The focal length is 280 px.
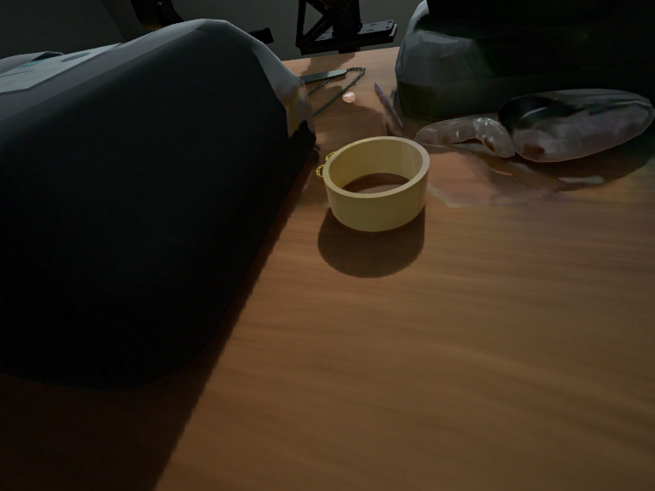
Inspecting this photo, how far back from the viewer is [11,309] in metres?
0.114

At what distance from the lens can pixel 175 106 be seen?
16.9cm

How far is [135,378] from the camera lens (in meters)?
0.153

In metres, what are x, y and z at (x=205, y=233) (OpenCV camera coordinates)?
(-0.072, -0.007, 0.167)

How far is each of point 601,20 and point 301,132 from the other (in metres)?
0.296

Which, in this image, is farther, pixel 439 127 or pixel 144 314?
pixel 439 127

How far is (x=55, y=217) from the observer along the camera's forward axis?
11.8 centimetres

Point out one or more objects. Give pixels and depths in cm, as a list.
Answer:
- yellow tape roll [373, 216]: 22.4 cm
- chainsaw guide bar [333, 74]: 47.8 cm

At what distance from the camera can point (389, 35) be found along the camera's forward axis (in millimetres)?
583

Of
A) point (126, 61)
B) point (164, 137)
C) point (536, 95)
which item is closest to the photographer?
point (164, 137)

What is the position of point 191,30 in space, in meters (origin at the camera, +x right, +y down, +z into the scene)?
(-0.103, -0.163, 0.211)

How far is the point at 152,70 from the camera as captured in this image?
0.559ft

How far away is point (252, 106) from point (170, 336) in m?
0.173

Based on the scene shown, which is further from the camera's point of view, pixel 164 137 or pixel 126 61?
pixel 126 61

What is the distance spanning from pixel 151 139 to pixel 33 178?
0.054 meters

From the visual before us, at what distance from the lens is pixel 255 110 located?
0.218m

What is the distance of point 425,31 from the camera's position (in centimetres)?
33.6
